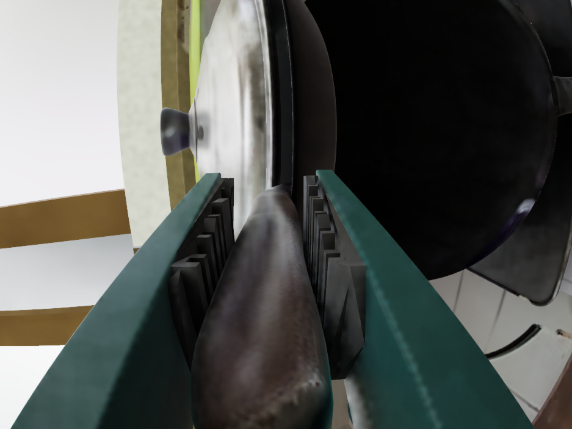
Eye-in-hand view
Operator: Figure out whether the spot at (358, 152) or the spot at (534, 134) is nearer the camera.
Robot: spot at (534, 134)
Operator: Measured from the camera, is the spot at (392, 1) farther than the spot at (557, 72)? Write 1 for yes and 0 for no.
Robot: 1
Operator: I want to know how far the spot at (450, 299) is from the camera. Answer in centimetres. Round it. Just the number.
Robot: 40
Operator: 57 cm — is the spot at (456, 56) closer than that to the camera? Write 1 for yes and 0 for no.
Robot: 1
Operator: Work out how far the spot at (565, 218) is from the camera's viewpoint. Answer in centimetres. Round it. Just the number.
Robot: 17
